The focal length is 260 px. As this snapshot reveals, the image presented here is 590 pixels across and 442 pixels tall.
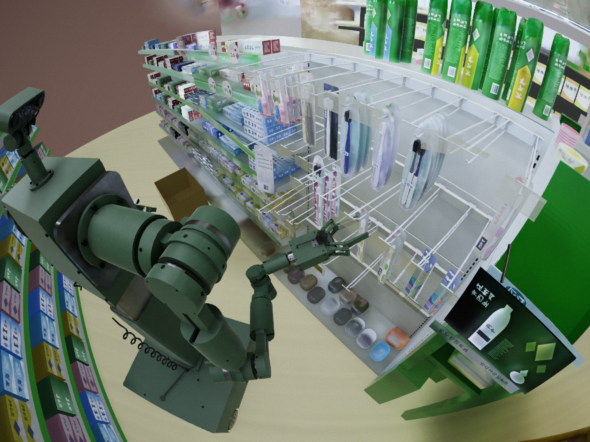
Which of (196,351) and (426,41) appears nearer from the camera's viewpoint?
(426,41)

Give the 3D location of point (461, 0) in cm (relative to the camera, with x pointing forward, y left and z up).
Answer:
(44.2, -46.7, 61.9)

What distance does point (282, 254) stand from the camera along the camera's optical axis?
2.505 feet

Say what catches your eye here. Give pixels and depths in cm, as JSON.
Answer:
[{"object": "lilac single toothbrush pack", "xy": [378, 154], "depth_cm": 58.0}, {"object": "green spray can", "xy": [548, 99], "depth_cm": 45.7}]

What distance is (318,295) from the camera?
1.507 m

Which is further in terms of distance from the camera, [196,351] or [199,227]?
[196,351]

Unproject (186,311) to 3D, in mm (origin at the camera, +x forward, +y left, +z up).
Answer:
(333, 152, -127)

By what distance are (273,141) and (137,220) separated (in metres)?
0.922

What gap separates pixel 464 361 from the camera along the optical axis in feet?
1.895

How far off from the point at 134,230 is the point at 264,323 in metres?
0.393

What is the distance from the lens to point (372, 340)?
4.243 feet

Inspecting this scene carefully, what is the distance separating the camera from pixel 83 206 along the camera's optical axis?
0.350 metres

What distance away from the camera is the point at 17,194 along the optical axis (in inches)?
13.79

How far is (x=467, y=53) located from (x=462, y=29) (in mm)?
79

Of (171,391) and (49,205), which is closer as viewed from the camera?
(49,205)

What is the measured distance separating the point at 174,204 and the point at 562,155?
225.6 cm

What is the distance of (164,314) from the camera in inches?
31.26

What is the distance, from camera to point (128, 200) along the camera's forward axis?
1.510 ft
